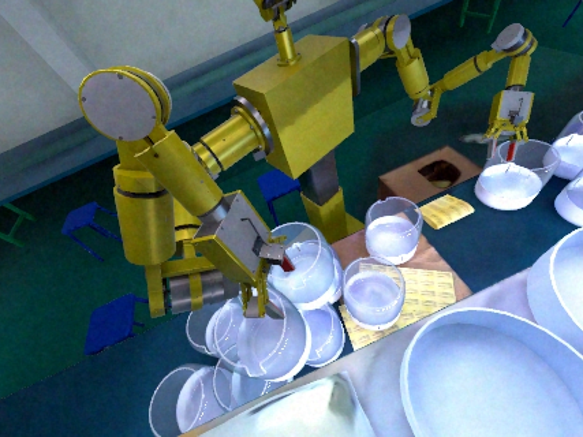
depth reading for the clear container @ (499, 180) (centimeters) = 79.6
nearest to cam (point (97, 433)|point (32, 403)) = point (97, 433)
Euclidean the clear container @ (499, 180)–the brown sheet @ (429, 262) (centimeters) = 35.7
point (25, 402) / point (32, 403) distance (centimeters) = 3.9
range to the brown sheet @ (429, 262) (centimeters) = 82.9
